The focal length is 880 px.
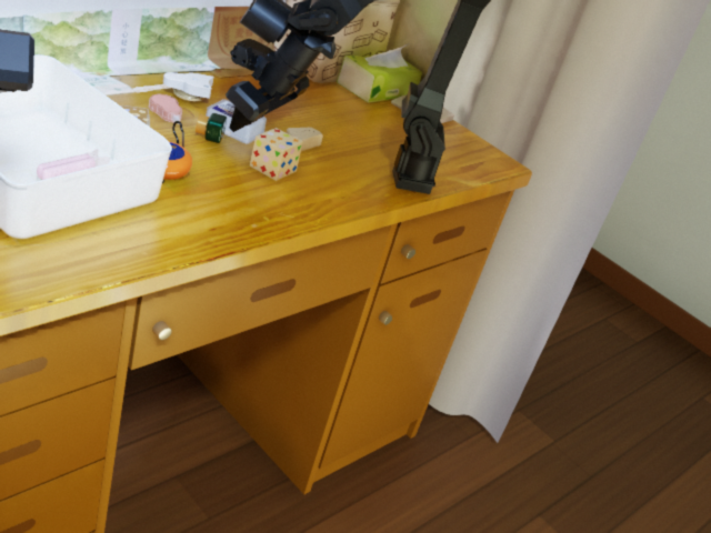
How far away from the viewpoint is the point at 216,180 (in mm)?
1375

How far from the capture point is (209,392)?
2.058 m

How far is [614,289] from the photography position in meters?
2.915

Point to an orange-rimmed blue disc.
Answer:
(180, 167)

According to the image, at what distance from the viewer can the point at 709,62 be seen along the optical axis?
8.311 ft

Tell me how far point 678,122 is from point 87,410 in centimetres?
204.4

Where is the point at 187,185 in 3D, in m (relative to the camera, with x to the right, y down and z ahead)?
(-0.256, -0.122, 1.340)

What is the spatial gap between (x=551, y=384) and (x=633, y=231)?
2.302 ft

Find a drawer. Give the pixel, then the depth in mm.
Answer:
(62,442), 1236 mm

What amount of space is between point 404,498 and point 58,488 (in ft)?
2.854

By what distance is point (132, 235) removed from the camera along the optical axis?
1.199 m

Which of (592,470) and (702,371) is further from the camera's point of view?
(702,371)

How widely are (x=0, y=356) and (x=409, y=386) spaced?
102.2cm

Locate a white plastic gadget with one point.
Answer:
[200,81]

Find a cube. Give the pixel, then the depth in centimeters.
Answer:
[281,147], 139.7 centimeters

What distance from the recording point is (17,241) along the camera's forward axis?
1.127 m

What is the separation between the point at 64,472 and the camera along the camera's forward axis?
127.8cm

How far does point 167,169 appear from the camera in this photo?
1.315m

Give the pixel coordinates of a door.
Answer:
(389,345)

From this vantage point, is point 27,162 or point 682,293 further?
point 682,293

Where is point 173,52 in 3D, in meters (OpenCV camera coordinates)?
(-0.348, -0.410, 1.690)

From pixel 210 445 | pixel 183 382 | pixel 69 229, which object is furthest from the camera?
pixel 183 382
